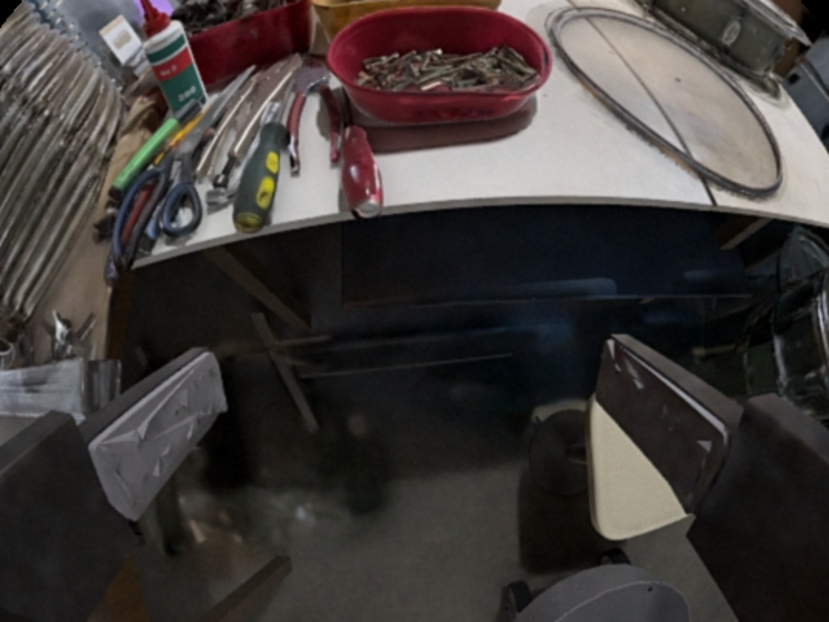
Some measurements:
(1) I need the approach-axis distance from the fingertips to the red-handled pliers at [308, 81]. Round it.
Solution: around 30 centimetres
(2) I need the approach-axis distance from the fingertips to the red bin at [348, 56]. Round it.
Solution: around 27 centimetres
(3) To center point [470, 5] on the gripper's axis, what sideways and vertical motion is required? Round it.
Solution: 6 centimetres to the right, then 28 centimetres up
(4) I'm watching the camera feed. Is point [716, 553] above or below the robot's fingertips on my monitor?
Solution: below
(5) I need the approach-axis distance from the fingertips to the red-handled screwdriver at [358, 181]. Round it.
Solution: around 19 centimetres
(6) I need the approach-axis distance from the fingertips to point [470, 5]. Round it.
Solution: around 29 centimetres
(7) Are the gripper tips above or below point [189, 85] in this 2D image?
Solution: below
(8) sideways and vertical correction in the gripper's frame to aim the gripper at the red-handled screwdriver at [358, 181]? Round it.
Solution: 4 centimetres to the left, then 6 centimetres up
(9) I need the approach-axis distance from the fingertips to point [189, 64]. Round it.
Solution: around 27 centimetres
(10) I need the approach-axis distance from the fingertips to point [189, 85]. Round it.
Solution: around 28 centimetres
